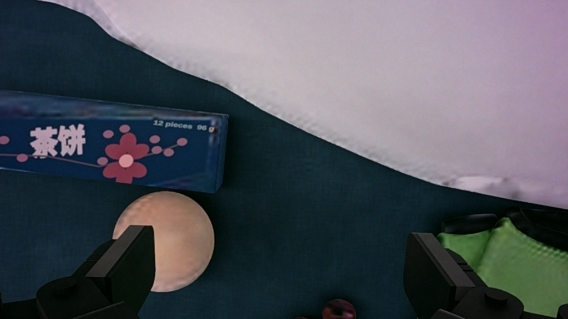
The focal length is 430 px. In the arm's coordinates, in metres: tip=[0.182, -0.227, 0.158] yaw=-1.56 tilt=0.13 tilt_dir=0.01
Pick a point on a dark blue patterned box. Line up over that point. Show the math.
Dark blue patterned box: pixel (158, 152)
Spot straight below the gripper: (280, 178)
Error right in the image ≈ -0.075 m
Error up in the image ≈ 0.020 m
Image right, in the arm's axes = (cos(yaw), sin(yaw)) = (cos(-1.56), sin(-1.56)) = (0.011, -1.000)
Image up, in the arm's axes = (-sin(yaw), cos(yaw)) = (1.000, 0.011)
Move = error right * image right + error up * image up = -0.075 * (0.011, -1.000) + 0.020 * (1.000, 0.011) = (0.019, 0.075) m
Goal = tip + move = (0.182, -0.227) + (0.019, 0.075) = (0.201, -0.152) m
Length of the move = sqrt(0.019^2 + 0.075^2) = 0.077 m
Already lined up (within 0.02 m)? 0.077 >= 0.02, so no
